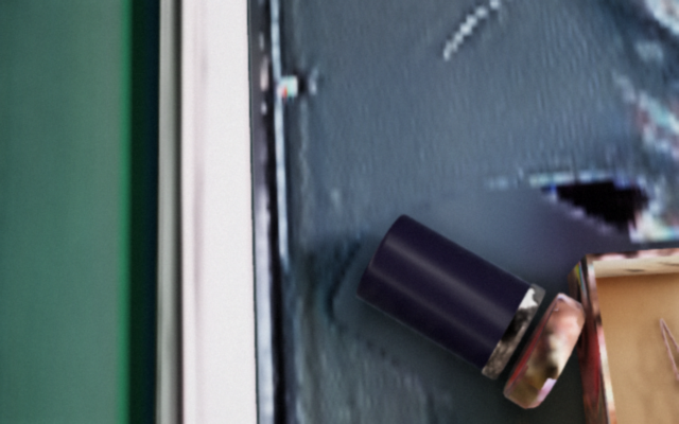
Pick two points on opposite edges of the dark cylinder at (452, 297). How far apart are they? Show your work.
Actual size ≈ 9.8 cm
Endpoints: (374, 252), (521, 336)
Apparent size = √((521 − 374)² + (336 − 252)²) = 169 px
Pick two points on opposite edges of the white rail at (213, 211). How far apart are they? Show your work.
Actual size ≈ 6.5 cm
Endpoints: (156, 211), (251, 211)
Apparent size = 251 − 156 = 95 px
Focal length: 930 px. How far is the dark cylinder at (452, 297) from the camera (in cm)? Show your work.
Depth = focal length × actual size ÷ apparent size = 930 × 9.8 ÷ 169 = 53.9 cm
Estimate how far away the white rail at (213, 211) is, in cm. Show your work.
Depth = focal length × actual size ÷ apparent size = 930 × 6.5 ÷ 95 = 63.6 cm
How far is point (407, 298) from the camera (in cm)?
55.1
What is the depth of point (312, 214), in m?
0.627
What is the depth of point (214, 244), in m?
0.620
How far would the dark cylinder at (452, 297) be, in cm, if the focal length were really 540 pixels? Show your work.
Depth = focal length × actual size ÷ apparent size = 540 × 9.8 ÷ 169 = 31.3 cm
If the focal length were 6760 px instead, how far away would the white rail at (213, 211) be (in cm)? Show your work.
Depth = focal length × actual size ÷ apparent size = 6760 × 6.5 ÷ 95 = 462.5 cm
